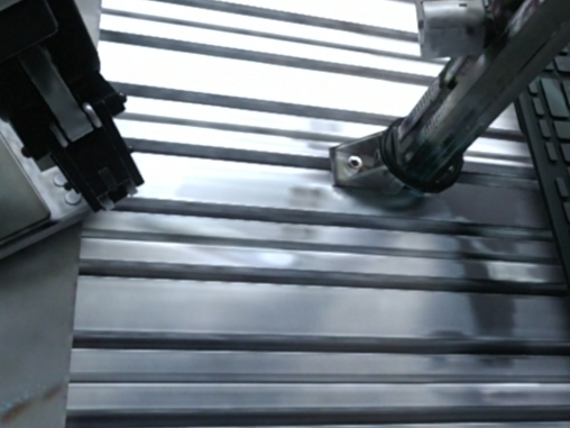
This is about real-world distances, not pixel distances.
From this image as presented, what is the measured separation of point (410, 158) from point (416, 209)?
51 millimetres

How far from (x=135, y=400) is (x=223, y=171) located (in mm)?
146

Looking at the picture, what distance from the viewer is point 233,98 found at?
17.64 inches

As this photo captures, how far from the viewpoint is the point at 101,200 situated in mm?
325

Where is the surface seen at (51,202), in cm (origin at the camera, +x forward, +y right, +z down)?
(36.7, -12.5, -0.6)

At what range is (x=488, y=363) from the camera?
0.411 metres

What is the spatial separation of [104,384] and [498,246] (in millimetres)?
263

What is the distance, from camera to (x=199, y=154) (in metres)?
0.435

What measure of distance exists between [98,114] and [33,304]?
0.419 ft

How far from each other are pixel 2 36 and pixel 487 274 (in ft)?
1.067

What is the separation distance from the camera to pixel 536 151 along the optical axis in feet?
1.555

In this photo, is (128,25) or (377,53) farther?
(377,53)

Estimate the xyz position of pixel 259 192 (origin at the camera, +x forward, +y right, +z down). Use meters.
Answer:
(0.421, -0.015, -0.013)

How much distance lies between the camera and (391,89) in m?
0.486

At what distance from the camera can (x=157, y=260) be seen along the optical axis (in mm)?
384

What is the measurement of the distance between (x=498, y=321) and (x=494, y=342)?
14 millimetres

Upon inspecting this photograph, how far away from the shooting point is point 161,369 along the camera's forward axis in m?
0.359

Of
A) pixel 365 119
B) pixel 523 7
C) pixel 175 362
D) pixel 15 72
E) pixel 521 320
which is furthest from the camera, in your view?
pixel 365 119

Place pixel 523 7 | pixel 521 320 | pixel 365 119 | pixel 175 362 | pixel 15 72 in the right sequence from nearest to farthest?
1. pixel 15 72
2. pixel 523 7
3. pixel 175 362
4. pixel 521 320
5. pixel 365 119

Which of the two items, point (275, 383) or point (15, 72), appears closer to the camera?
point (15, 72)

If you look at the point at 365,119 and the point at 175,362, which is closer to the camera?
the point at 175,362

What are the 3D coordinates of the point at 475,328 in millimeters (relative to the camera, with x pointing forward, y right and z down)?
(419, 118, 71)

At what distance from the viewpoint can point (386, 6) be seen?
0.522 meters
